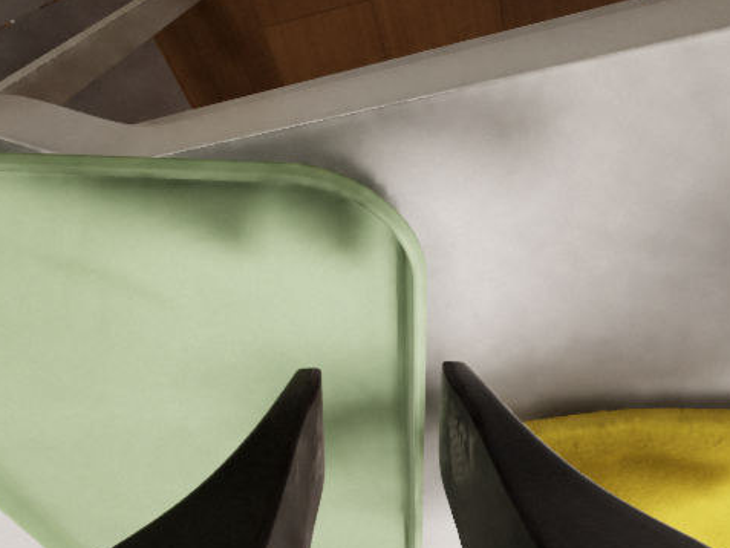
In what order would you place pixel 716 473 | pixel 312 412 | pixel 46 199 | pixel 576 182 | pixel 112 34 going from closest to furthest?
pixel 312 412 < pixel 576 182 < pixel 46 199 < pixel 716 473 < pixel 112 34

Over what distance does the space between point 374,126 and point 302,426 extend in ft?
0.259

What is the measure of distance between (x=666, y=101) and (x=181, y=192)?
12.8 centimetres

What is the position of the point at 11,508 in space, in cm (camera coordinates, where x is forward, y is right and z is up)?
(34.1, -22.3, -14.9)

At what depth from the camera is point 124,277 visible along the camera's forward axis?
187 mm

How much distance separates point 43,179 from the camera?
163mm

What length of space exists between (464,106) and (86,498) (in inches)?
13.19

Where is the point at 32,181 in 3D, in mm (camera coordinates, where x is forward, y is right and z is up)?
(164, -101, 28)

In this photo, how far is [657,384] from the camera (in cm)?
18.3

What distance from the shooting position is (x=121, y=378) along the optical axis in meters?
0.232

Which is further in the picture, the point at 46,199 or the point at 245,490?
the point at 46,199

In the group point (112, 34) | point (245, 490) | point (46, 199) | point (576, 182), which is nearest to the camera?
point (245, 490)

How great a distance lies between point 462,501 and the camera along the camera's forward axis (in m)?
0.097

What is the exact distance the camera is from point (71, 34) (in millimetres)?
726

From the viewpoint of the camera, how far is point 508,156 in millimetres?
135

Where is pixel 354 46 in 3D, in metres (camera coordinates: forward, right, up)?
(0.868, -0.017, 0.368)

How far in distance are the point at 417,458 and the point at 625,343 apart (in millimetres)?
91

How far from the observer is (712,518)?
216 millimetres

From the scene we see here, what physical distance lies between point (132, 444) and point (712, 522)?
0.877ft

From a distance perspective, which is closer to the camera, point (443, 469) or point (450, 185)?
point (443, 469)

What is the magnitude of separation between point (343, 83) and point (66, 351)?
16.4 centimetres

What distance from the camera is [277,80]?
92.9cm

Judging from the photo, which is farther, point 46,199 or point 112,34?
point 112,34
